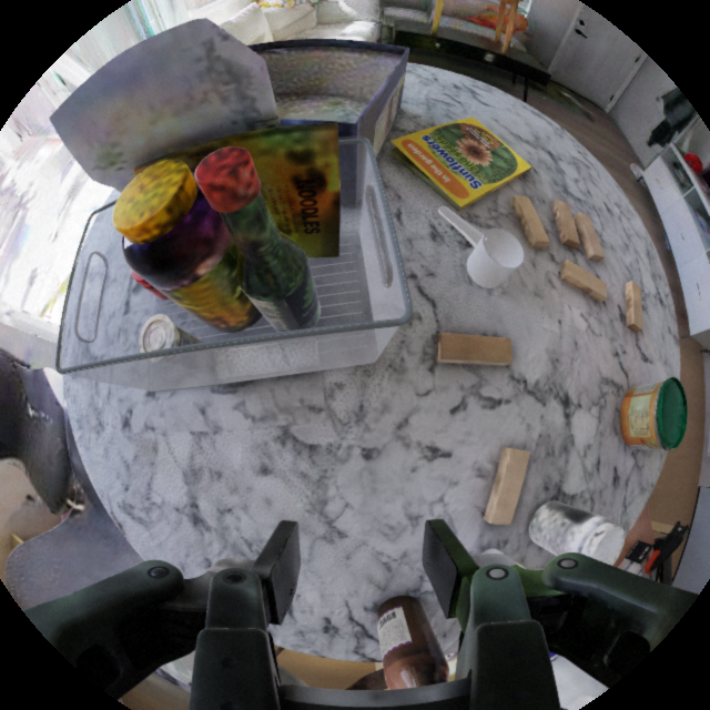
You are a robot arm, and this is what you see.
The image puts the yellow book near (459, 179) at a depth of 303 mm.
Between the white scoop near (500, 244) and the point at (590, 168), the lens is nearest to the white scoop near (500, 244).
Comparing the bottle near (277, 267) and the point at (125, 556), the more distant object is the point at (125, 556).
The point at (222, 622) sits 33 mm from the camera.
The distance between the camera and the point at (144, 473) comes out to 234 mm.
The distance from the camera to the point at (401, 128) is 339 mm.
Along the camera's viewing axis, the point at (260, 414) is 252 mm out.
